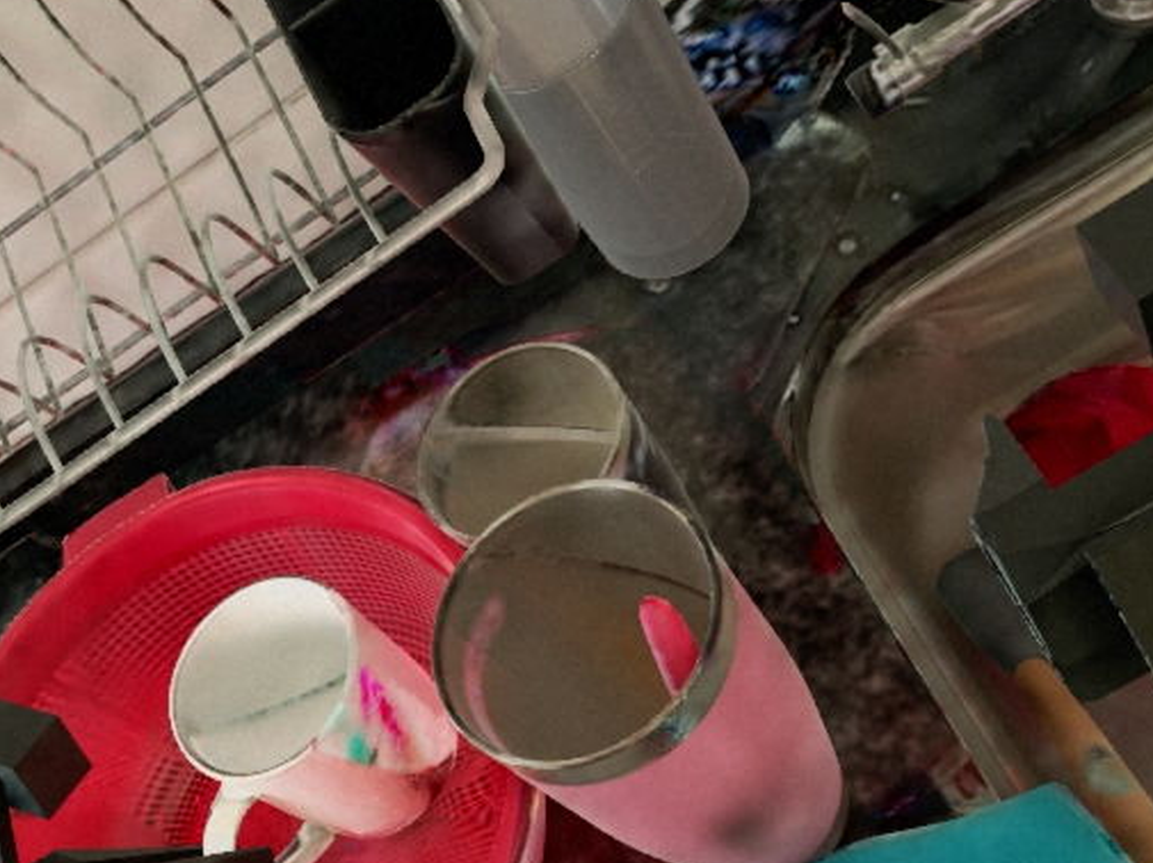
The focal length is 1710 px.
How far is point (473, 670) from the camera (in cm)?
53.0
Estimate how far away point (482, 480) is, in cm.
65.6
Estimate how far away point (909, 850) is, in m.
0.57
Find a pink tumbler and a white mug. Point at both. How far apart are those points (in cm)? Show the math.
Pink tumbler: at (501, 674), depth ≈ 54.2 cm
White mug: at (261, 695), depth ≈ 68.3 cm
Offset across the image ≈ 9.0 cm
Depth offset = 68.3 - 54.2 = 14.1 cm
Distance = √(offset across the image² + depth offset²) = √(9.0² + 14.1²) = 16.7 cm
